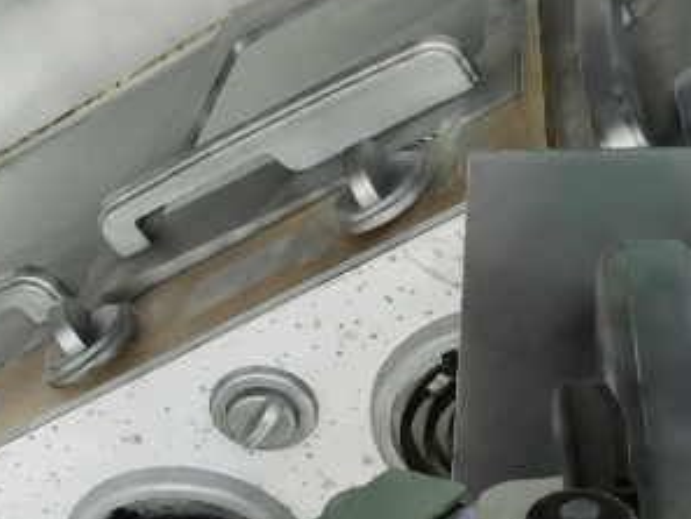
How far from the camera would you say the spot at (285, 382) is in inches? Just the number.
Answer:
22.8
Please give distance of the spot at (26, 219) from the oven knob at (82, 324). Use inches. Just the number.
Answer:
13.0
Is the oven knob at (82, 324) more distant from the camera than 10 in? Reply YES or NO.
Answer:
YES
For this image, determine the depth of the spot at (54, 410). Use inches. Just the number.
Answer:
24.7
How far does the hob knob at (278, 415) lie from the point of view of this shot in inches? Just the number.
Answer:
22.7
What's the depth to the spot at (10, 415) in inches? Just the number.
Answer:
26.3
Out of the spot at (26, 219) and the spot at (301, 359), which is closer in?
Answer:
spot at (301, 359)
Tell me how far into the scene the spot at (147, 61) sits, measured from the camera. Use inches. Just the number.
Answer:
43.7
